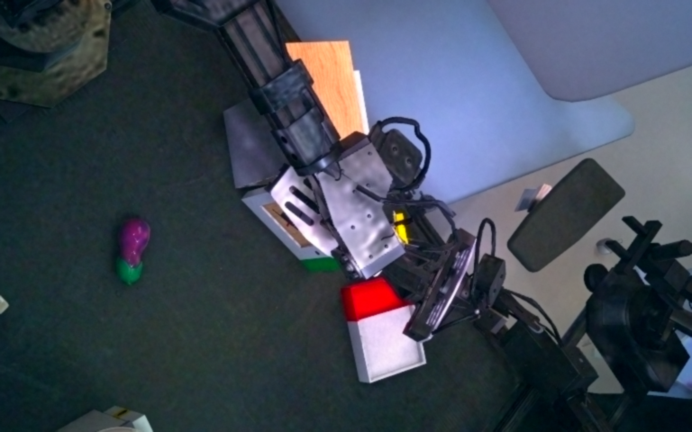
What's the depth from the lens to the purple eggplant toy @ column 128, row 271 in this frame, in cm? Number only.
100.8
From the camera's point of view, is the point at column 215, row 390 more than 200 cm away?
Nope.
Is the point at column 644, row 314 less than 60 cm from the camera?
Nope.
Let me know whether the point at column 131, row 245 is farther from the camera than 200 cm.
Nope.
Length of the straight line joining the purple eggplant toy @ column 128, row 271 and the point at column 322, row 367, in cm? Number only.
31.6
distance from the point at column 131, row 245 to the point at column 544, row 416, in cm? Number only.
76.0
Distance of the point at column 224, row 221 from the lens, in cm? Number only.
111.1
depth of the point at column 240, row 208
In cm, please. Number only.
112.4
